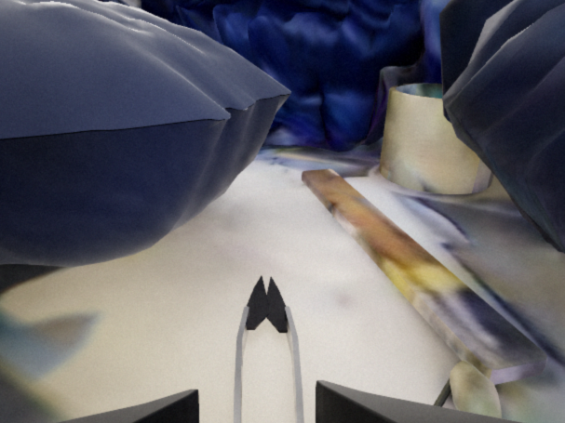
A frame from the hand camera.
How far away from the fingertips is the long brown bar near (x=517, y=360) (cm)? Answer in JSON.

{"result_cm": 9.7}

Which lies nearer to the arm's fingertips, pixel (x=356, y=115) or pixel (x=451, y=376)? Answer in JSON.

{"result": "pixel (x=451, y=376)"}

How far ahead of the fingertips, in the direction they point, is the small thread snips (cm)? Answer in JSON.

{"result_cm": 6.4}

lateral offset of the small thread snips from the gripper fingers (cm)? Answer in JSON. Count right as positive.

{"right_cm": 0.6}

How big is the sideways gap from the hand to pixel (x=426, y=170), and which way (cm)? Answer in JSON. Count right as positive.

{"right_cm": 12.1}

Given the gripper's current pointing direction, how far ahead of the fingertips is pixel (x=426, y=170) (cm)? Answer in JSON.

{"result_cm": 19.2}

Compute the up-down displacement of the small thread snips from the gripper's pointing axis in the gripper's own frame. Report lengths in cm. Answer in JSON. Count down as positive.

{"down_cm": -1.4}

